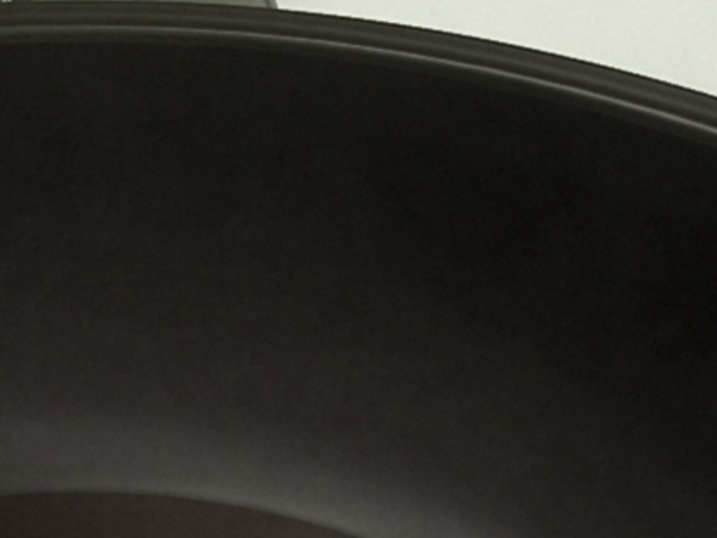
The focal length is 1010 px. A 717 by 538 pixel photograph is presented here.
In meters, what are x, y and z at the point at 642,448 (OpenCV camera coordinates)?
(0.037, 0.023, 0.141)

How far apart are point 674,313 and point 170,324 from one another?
7.0cm

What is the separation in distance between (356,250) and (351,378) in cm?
1.9

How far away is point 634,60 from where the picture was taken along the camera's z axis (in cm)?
22.9

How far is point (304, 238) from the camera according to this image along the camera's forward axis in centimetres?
14.5

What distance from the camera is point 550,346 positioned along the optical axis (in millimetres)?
143

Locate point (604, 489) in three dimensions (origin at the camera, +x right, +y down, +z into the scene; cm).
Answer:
(3.2, 2.9, 14.2)

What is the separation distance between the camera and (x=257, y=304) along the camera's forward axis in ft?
0.49

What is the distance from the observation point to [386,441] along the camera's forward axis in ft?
0.49

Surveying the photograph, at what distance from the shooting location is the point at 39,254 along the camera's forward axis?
0.15 m

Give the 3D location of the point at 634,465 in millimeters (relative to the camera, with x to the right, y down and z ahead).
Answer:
(36, 26, 141)

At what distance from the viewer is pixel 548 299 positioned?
140 mm

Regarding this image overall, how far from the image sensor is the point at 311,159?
13.9cm

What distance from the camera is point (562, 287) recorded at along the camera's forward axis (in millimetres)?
139
